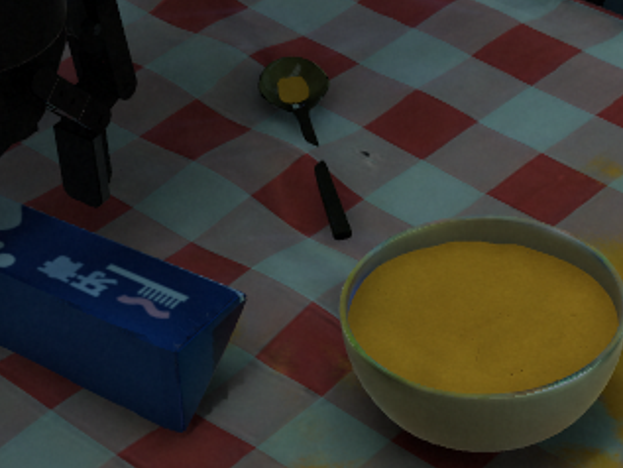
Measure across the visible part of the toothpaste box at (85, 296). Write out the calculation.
Real size ~ 6.0 cm
Edges: (55, 371), (108, 239)
Size in the image = sqrt((108 - 55)**2 + (371 - 239)**2) = 142 px
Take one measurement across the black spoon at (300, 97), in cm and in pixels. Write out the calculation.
Real size ~ 2.8 cm
Edges: (287, 111), (326, 72)
Size in the image = sqrt((326 - 287)**2 + (111 - 72)**2) = 55 px
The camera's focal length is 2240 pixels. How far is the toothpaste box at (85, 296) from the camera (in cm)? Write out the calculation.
Depth = focal length * real size / size in the image = 2240 * 6.0 / 142 = 94.6 cm
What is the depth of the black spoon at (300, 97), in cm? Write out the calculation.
Depth = focal length * real size / size in the image = 2240 * 2.8 / 55 = 114.0 cm
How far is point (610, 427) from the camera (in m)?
0.902
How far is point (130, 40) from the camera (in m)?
1.146
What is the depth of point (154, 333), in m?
0.888
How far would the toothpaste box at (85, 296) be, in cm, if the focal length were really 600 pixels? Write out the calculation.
Depth = focal length * real size / size in the image = 600 * 6.0 / 142 = 25.4 cm
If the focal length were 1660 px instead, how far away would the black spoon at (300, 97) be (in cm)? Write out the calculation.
Depth = focal length * real size / size in the image = 1660 * 2.8 / 55 = 84.5 cm
